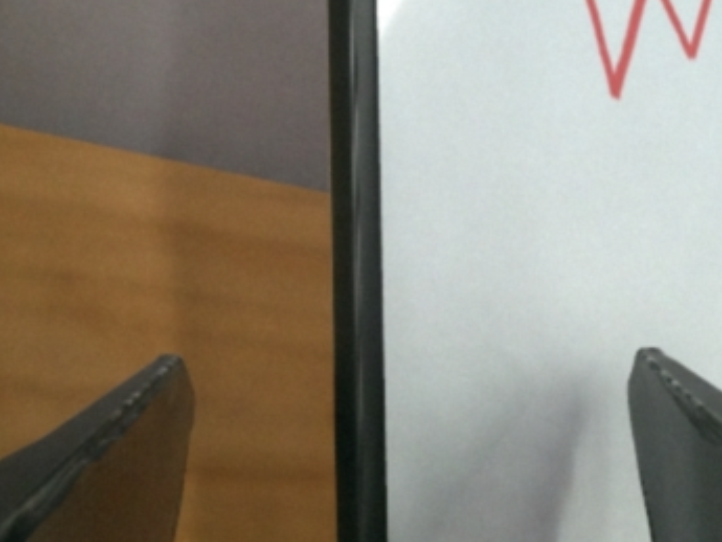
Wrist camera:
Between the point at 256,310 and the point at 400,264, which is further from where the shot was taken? the point at 256,310
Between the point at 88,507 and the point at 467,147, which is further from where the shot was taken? the point at 467,147
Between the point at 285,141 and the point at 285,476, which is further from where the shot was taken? the point at 285,141
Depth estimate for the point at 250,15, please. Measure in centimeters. approx. 31.5 cm
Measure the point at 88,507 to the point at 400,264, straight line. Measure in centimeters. approx. 5.2 cm
